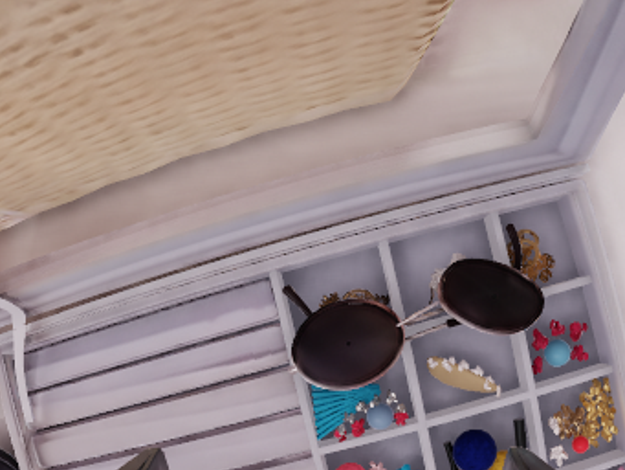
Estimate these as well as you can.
Q: What's the distance from my viewpoint to the jewelry display case at (224, 85)?
[1] 0.281 meters [2] 0.467 meters [3] 0.170 meters
A: 3
Q: Give me the direct distance from the jewelry display case at (224, 85) to the black round sunglasses at (376, 333).
[1] 0.264 meters [2] 0.125 meters [3] 0.556 meters
A: 2
Q: How far does the multicolor pom pom accessory at (464, 456) lie from the point of view of this shot?
[1] 0.235 meters [2] 0.851 meters [3] 0.361 meters [4] 0.554 meters
A: 1
Q: Depth estimate for the spot at (90, 340), please.
[1] 0.262 meters [2] 0.123 meters [3] 0.085 meters [4] 0.180 meters
A: 1
Q: Tell me how far into the scene the black round sunglasses at (376, 333) sits, measured from the camera.
[1] 0.236 meters [2] 0.845 meters [3] 0.446 meters
A: 1
Q: In the actual world, the multicolor pom pom accessory at (464, 456) is how far from the spot at (165, 335)?
[1] 0.483 meters [2] 0.155 meters [3] 0.274 meters
A: 2
